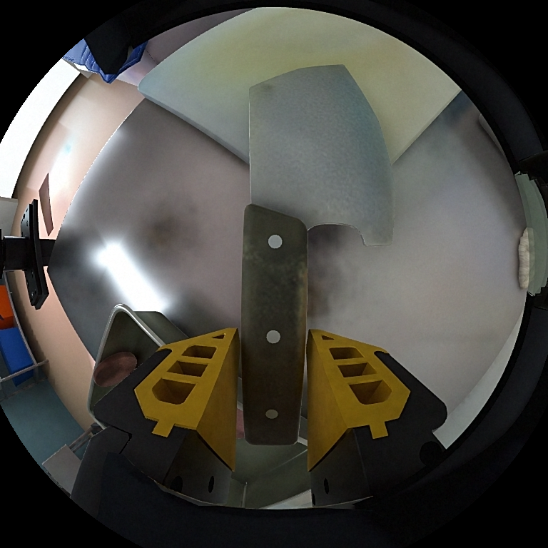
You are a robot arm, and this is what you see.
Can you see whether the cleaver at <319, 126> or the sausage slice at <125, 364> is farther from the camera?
The sausage slice
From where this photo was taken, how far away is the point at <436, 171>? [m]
Approx. 0.149m
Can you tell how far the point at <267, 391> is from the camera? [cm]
Approx. 8.1cm
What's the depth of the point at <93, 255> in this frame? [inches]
Approx. 7.5in
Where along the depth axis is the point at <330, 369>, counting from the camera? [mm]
Approx. 56mm
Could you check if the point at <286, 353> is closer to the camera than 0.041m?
No
